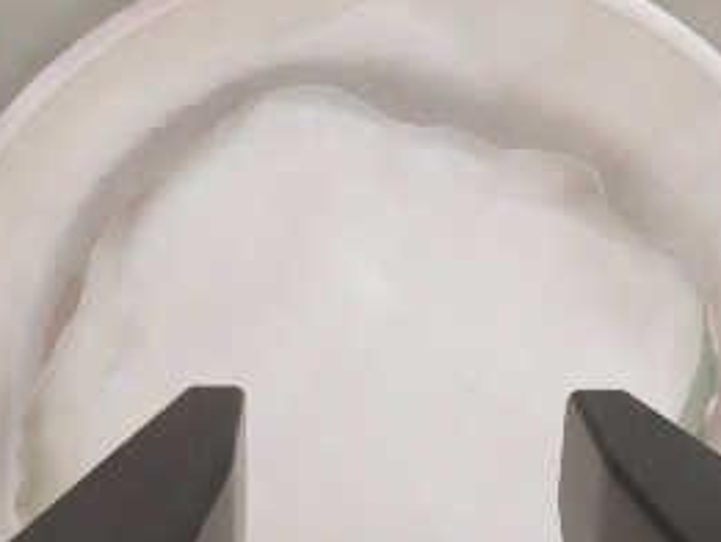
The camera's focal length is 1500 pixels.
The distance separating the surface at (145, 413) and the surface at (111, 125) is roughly 3.8 cm.
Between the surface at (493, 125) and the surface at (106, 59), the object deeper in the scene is the surface at (493, 125).
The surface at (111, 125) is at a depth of 19.4 cm.
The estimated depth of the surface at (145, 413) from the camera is 19.4 cm.
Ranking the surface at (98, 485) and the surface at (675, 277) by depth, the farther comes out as the surface at (675, 277).
